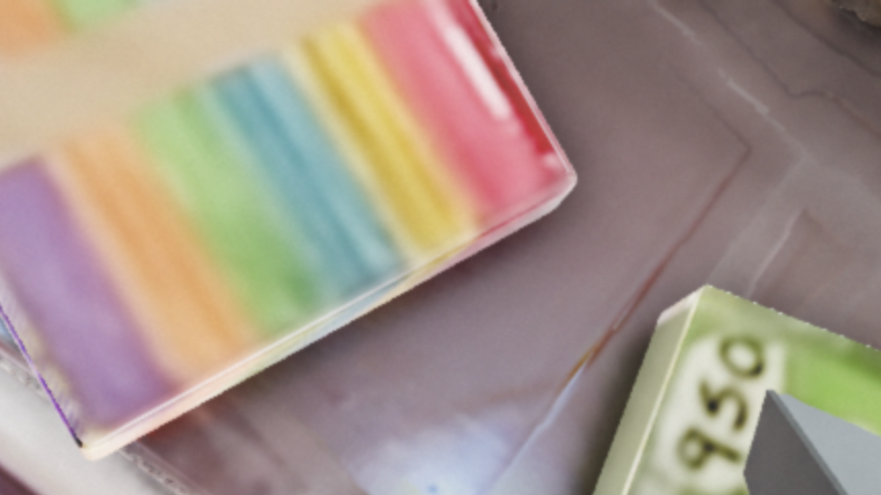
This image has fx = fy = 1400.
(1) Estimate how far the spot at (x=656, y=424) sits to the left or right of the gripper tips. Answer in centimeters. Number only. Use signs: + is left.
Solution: -6
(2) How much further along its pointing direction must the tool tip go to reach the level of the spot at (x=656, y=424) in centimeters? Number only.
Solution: 9
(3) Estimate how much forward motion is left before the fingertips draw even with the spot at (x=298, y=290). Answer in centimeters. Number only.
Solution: 11
